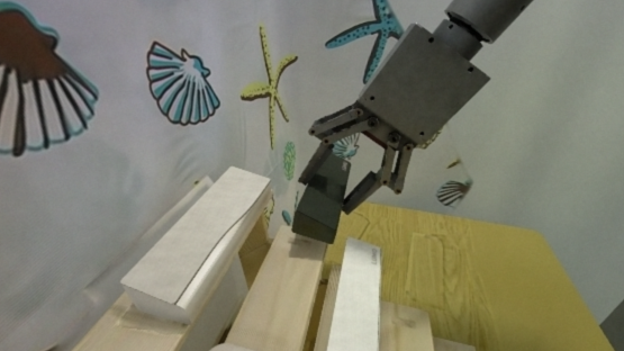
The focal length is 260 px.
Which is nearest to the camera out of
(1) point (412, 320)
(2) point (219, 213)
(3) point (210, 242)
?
(3) point (210, 242)

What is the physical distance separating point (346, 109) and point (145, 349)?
273mm

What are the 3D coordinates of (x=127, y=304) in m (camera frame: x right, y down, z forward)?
(-0.144, 0.100, 0.201)

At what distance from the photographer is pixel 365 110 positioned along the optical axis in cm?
27.1

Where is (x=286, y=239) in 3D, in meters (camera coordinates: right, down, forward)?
(-0.034, 0.081, 0.334)

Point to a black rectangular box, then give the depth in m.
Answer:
[314,203], 0.302 m

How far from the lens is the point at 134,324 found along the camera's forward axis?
0.188 meters

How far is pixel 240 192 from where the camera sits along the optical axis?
0.273 meters

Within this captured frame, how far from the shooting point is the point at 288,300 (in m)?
0.264

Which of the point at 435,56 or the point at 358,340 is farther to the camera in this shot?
the point at 358,340

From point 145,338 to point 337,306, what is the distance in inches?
7.03

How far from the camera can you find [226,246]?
222 millimetres

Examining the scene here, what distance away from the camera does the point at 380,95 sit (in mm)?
252

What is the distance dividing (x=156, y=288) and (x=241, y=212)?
0.093m

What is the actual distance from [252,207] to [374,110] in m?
0.157

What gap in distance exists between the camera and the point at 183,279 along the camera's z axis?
0.618 feet

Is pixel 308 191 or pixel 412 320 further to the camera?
pixel 412 320

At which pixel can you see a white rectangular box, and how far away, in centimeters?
(180,262), 19.8 centimeters

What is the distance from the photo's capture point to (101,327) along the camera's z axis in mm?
187
